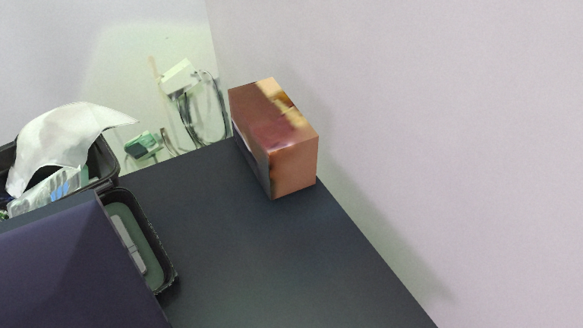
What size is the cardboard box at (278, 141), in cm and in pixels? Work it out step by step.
Real size ≈ 24.1 cm
Edges: (245, 84), (305, 187)
Size in the image = sqrt((305 - 245)^2 + (187 - 84)^2) = 119 px
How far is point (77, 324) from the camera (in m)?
0.42
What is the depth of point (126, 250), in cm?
42.5
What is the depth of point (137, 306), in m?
0.47
